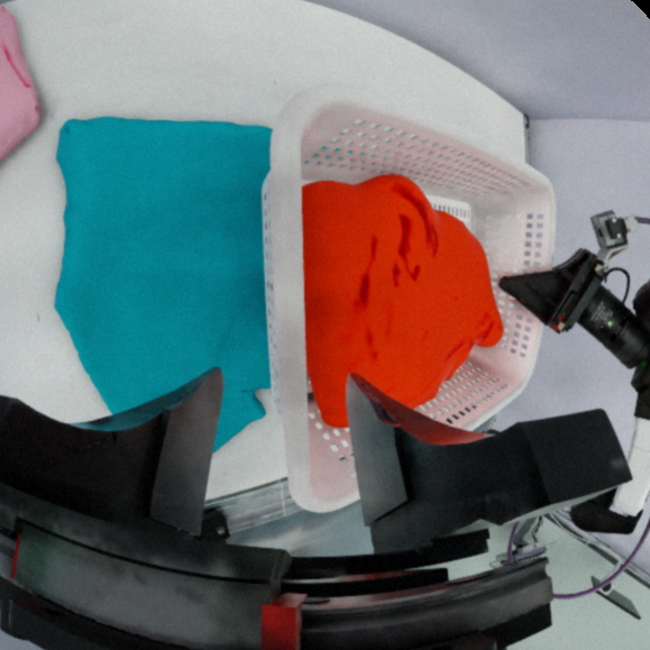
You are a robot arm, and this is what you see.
Query: Let me know the depth of the white basket near (282, 220). Reply in plain English.
Result: Its depth is about 12.7cm.
Query: From the camera's point of view, is the surface at (296, 482) or the surface at (290, 232) farther away? Reply in plain English.
Result: The surface at (296, 482) is further.
Query: Quick check: how far is the surface at (451, 118) from the white basket near (282, 220)? Reply in plain English.
Result: The distance is about 49.3cm.
Query: Report the depth value at the surface at (476, 212). Reply in plain English.
Result: 35.9cm or so.
Query: What distance separates the surface at (236, 464) from the camera? Reply in plain English.
Result: Close to 41.4cm.
Query: the depth at the surface at (381, 211)? Reply in plain English.
Result: It's 22.0cm away.
Query: What distance separates the surface at (5, 198) from the camera? Reply in plain English.
Result: About 18.1cm from the camera.
